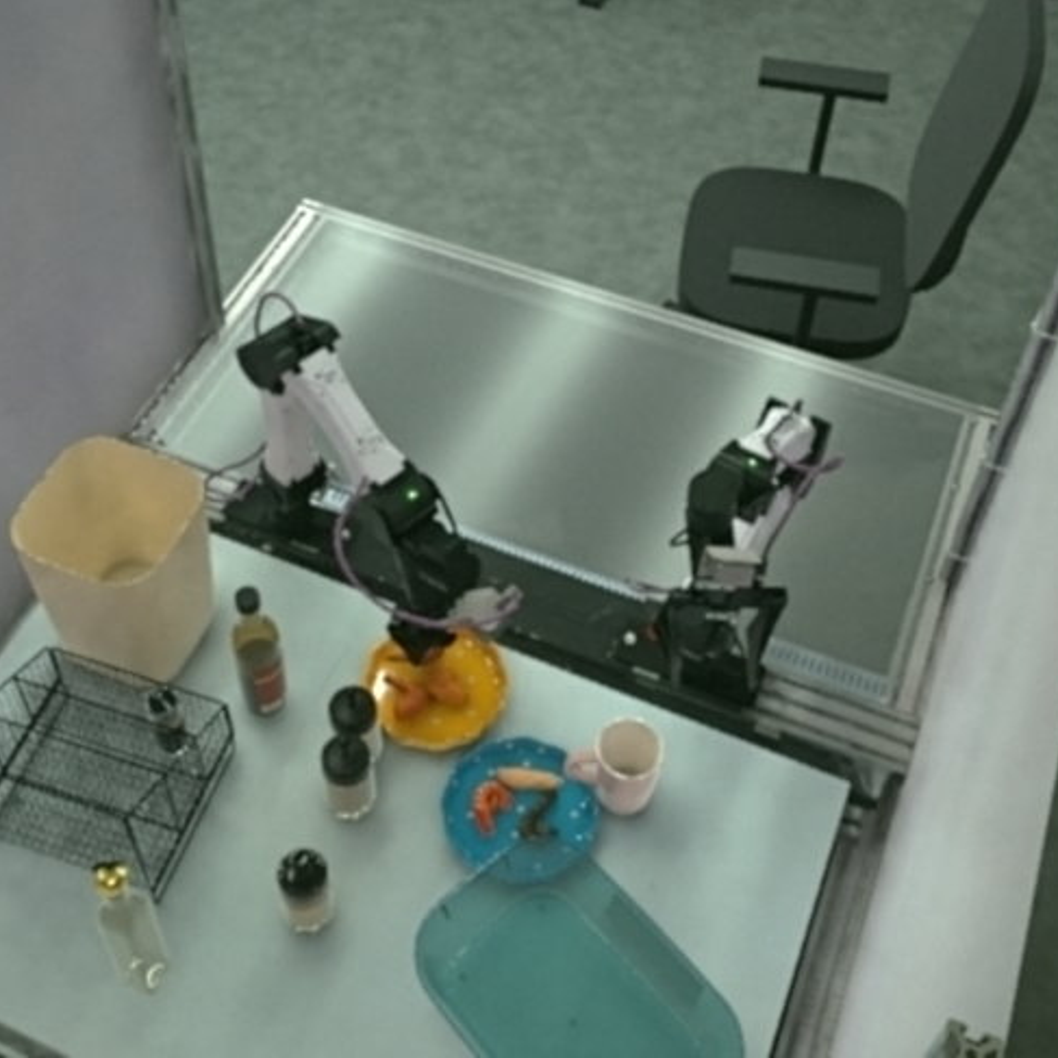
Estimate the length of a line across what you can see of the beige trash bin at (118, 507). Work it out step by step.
Real size ≈ 28.8 cm
Edge pixels: (13, 519), (215, 586)
Size in pixels = sqrt((215 - 13)^2 + (586 - 519)^2) = 213 px
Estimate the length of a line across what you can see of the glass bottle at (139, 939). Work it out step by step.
Real size ≈ 5.9 cm
Edge pixels: (108, 952), (160, 931)
Size in pixels = sqrt((160 - 108)^2 + (952 - 931)^2) = 56 px
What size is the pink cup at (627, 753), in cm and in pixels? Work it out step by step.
Real size ≈ 10.9 cm
Edge pixels: (597, 791), (651, 725)
Size in pixels = sqrt((651 - 597)^2 + (791 - 725)^2) = 85 px
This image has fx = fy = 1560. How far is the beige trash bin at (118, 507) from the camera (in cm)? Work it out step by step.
Distance from the camera = focal length * real size / size in pixels = 1560 * 28.8 / 213 = 210.9 cm
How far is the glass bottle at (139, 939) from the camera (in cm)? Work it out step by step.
Distance from the camera = focal length * real size / size in pixels = 1560 * 5.9 / 56 = 164.4 cm
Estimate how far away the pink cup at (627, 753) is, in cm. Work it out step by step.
Distance from the camera = focal length * real size / size in pixels = 1560 * 10.9 / 85 = 200.0 cm
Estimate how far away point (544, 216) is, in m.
3.891
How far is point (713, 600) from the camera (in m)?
1.826
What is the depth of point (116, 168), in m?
2.140
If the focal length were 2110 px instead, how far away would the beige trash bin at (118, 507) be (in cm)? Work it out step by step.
Distance from the camera = focal length * real size / size in pixels = 2110 * 28.8 / 213 = 285.3 cm
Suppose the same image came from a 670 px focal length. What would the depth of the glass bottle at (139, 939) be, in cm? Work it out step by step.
Distance from the camera = focal length * real size / size in pixels = 670 * 5.9 / 56 = 70.6 cm
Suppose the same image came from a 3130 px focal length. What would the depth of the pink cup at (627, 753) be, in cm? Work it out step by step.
Distance from the camera = focal length * real size / size in pixels = 3130 * 10.9 / 85 = 401.4 cm
